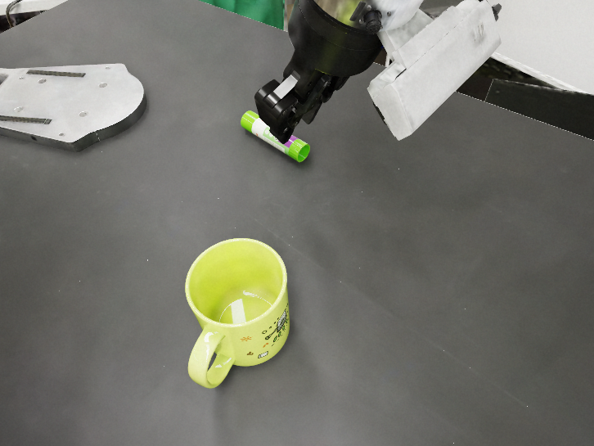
The depth of the silver metal plate at (60, 95) is 64.9 cm.
A straight line from the yellow-green mug at (249, 308) to the silver metal plate at (60, 95) would be 46.4 cm long.
The range from the camera to the yellow-green mug at (249, 308) is 44.3 cm.
The estimated distance from the point at (190, 32) to the point at (159, 371) is 61.9 cm.
